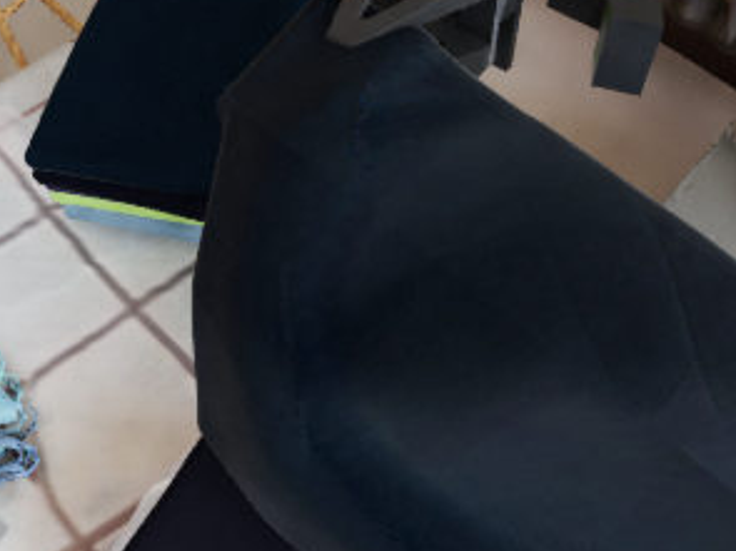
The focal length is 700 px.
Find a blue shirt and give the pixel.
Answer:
[138, 223]

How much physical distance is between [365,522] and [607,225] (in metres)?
0.137

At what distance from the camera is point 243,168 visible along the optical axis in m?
0.257

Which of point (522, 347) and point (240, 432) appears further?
point (240, 432)

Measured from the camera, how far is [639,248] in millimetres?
223

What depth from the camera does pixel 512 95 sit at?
1.541 meters

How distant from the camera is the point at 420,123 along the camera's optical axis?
243 millimetres

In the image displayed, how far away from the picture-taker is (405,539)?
0.245 metres

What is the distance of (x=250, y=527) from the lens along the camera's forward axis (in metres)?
0.363

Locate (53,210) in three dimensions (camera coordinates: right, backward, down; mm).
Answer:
(-338, -702, -64)

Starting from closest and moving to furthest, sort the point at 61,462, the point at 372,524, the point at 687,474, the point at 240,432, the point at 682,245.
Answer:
1. the point at 687,474
2. the point at 682,245
3. the point at 372,524
4. the point at 240,432
5. the point at 61,462

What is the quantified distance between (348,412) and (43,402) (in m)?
0.451

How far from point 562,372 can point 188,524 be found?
0.245m

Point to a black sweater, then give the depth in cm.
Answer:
(517,524), 22.3 cm

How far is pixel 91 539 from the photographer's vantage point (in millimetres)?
531

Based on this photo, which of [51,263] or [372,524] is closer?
[372,524]

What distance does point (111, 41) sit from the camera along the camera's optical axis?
0.637 meters

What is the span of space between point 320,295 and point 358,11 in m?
0.120

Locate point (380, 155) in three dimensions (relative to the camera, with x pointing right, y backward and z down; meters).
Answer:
(0.004, -0.232, -0.040)
